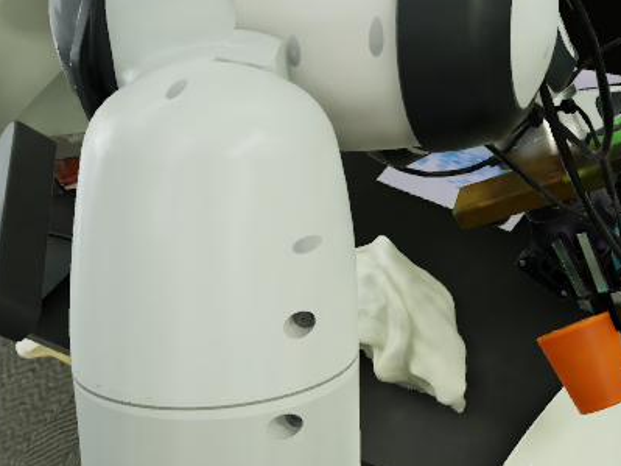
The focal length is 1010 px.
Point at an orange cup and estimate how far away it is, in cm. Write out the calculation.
Location: (593, 370)
Edge pixels: (573, 324), (607, 408)
Apparent size = √((607 - 573)² + (408 - 324)²) = 91 px
True size ≈ 8.3 cm
Distance = focal length × true size / apparent size = 1010 × 8.3 / 91 = 92.1 cm
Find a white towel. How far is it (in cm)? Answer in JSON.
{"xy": [405, 346], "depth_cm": 111.6}
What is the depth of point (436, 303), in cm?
114.0
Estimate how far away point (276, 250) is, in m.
0.335
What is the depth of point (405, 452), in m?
1.095
